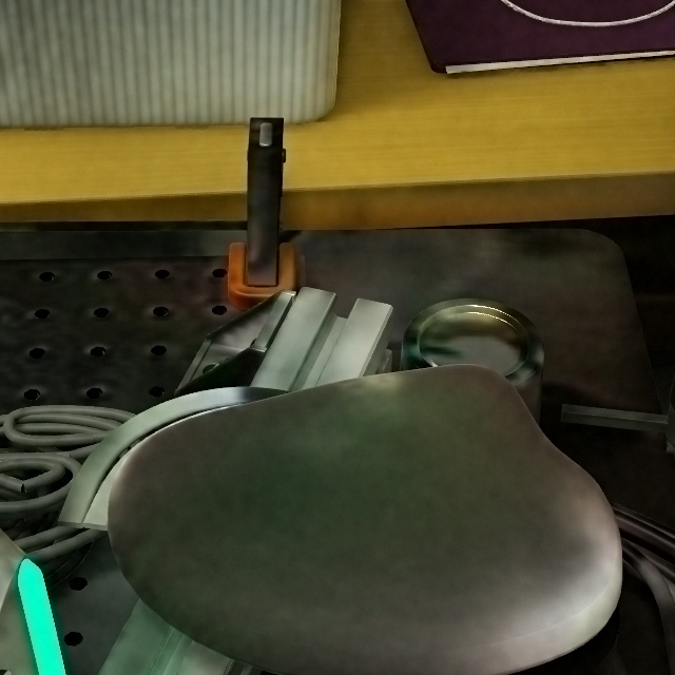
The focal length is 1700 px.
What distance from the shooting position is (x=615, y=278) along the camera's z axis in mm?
777

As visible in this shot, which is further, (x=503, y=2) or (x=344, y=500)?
(x=503, y=2)

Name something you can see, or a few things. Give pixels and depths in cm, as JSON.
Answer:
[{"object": "purple notebook", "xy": [444, 23], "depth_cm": 96.0}, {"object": "white charging cable", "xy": [589, 23], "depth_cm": 95.7}, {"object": "dark rounded blob", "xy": [296, 497], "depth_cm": 53.2}]

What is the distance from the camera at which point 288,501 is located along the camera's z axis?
1.741 ft

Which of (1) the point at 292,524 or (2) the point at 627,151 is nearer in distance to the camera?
(1) the point at 292,524

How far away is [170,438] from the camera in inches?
22.11

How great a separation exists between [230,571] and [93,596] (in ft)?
0.387

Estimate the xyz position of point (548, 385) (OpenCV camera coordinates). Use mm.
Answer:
(90, 20, 723)

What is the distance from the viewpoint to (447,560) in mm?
514

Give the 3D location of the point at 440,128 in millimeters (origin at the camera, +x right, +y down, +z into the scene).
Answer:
(54, -110, 894)

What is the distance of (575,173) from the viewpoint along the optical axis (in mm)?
863

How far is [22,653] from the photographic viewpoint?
0.468 m

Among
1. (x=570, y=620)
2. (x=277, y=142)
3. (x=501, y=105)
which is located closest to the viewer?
(x=570, y=620)

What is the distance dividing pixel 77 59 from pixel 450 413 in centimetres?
38.2

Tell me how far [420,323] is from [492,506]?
141 mm

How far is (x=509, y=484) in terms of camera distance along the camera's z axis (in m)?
0.537

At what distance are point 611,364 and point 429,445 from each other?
20.6cm

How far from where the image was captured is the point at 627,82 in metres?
0.930
